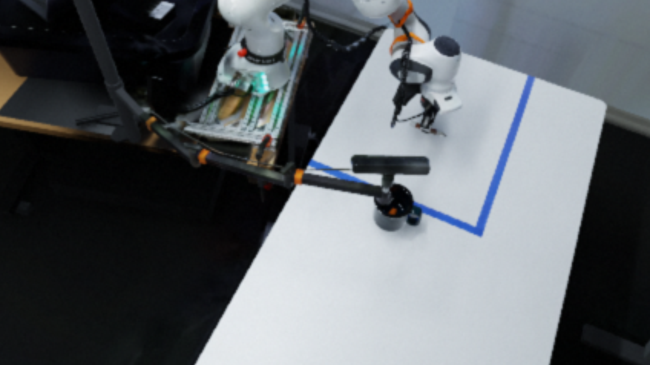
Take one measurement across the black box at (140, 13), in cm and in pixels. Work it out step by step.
Actual span ≈ 17.2 cm
Opposite edges: (113, 3), (171, 26)
Span in the image = √((171 - 113)² + (26 - 3)²) = 62 px
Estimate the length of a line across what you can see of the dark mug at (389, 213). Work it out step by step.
Actual span ≈ 12.3 cm
Opposite edges: (375, 223), (413, 199)
Span in the image = √((413 - 375)² + (223 - 199)²) = 45 px
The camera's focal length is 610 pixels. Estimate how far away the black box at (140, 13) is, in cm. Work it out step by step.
Distance = focal length × actual span / span in the image = 610 × 17.2 / 62 = 169.2 cm
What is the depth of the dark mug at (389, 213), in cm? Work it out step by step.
Distance = focal length × actual span / span in the image = 610 × 12.3 / 45 = 166.7 cm
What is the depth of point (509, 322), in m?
1.511
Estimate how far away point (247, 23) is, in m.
1.608
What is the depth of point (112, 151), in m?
2.355
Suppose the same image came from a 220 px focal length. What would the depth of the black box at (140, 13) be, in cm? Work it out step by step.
Distance = focal length × actual span / span in the image = 220 × 17.2 / 62 = 61.0 cm
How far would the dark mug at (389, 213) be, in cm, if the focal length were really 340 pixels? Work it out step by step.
Distance = focal length × actual span / span in the image = 340 × 12.3 / 45 = 92.9 cm
